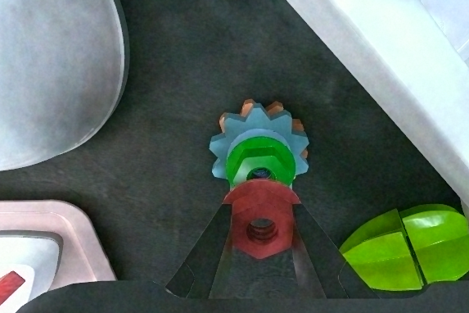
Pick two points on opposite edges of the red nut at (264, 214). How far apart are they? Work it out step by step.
True size ~ 3.1 cm
Edges: (255, 178), (274, 253)
Size in pixels = sqrt((274 - 255)**2 + (253 - 178)**2) = 77 px
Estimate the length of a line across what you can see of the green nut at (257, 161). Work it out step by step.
True size ~ 3.2 cm
Edges: (226, 162), (294, 161)
Size in pixels = sqrt((294 - 226)**2 + (162 - 161)**2) = 68 px
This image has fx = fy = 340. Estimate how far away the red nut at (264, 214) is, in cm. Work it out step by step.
Distance = focal length * true size / size in pixels = 340 * 3.1 / 77 = 13.7 cm
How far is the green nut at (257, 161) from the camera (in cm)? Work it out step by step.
Distance = focal length * true size / size in pixels = 340 * 3.2 / 68 = 16.0 cm
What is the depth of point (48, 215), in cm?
21.5
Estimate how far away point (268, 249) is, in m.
0.134
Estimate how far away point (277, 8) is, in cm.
16.4
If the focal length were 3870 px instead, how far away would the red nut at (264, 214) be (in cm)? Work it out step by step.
Distance = focal length * true size / size in pixels = 3870 * 3.1 / 77 = 155.8 cm
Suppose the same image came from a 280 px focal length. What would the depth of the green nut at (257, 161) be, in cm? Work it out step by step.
Distance = focal length * true size / size in pixels = 280 * 3.2 / 68 = 13.2 cm
